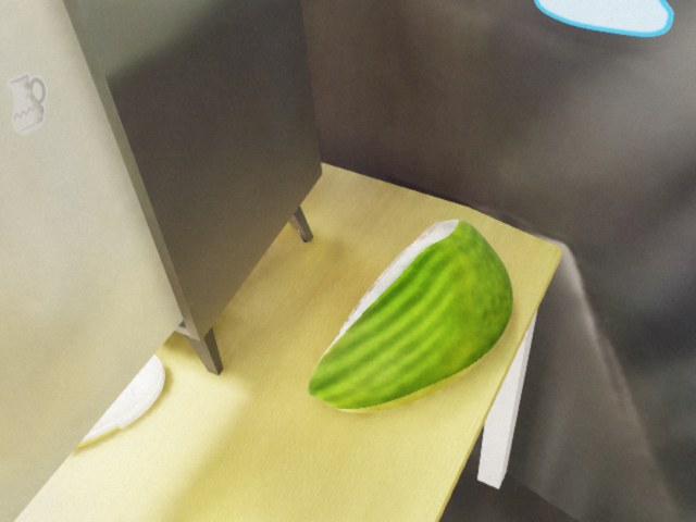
The camera sees pixel (245,22) at a depth of thirty-one inches.
Pixel (60,293) is at a depth of twenty-seven inches.
Comparing how far pixel (120,302) and pixel (444,266) are from the camera, the nearer is pixel (120,302).
